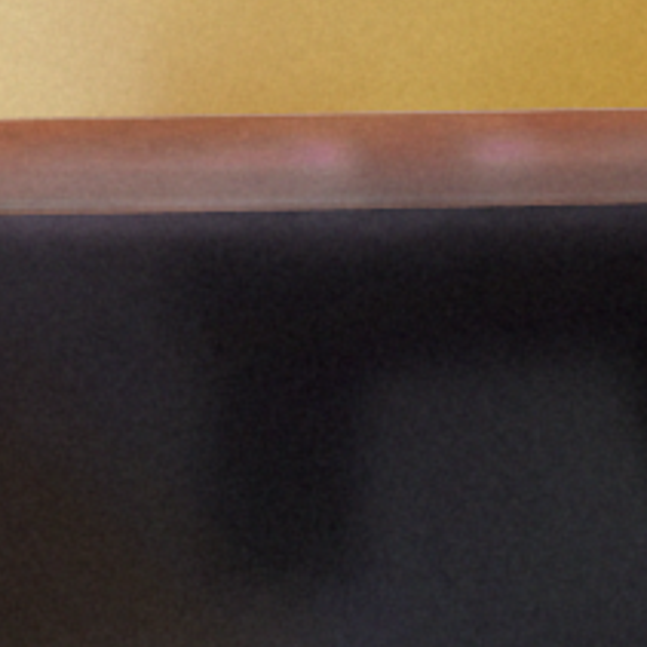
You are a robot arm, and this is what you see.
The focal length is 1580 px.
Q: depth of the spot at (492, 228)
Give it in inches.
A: 3.9 in
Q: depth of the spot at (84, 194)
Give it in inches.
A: 3.8 in
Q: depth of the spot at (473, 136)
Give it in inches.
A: 3.9 in
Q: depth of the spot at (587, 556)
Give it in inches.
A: 4.8 in
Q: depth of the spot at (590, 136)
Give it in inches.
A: 3.9 in
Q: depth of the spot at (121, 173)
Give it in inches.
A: 3.8 in
